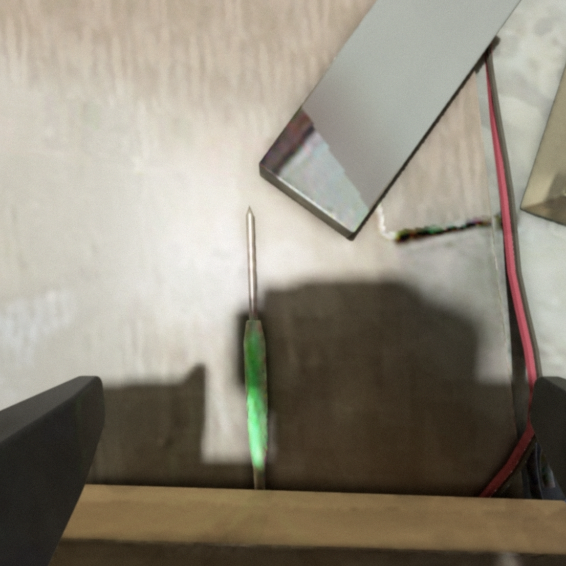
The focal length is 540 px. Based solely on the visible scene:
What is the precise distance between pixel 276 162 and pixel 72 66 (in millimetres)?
90

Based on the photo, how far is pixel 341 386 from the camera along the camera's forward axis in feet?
0.685

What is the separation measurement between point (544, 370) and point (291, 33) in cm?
17.4

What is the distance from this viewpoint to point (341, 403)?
20.9 centimetres

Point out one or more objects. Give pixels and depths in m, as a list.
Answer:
- grey rectangular block (441, 8): 0.194 m
- red cord (527, 335): 0.216 m

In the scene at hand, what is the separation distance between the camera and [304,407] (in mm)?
208

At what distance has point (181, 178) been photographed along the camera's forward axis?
208 mm

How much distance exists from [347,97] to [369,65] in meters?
0.014

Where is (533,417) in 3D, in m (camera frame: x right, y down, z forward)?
(0.050, 0.027, 0.108)

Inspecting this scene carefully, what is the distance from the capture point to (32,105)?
0.678ft

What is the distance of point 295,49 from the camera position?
0.210 metres

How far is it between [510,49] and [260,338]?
164 mm

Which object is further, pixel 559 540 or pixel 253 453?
pixel 253 453

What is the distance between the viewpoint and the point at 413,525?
175 millimetres

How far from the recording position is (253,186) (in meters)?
0.209

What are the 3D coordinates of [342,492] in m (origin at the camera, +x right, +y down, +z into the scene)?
(0.023, 0.080, 0.208)

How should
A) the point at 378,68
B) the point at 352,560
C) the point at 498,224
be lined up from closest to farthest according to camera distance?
the point at 352,560
the point at 378,68
the point at 498,224
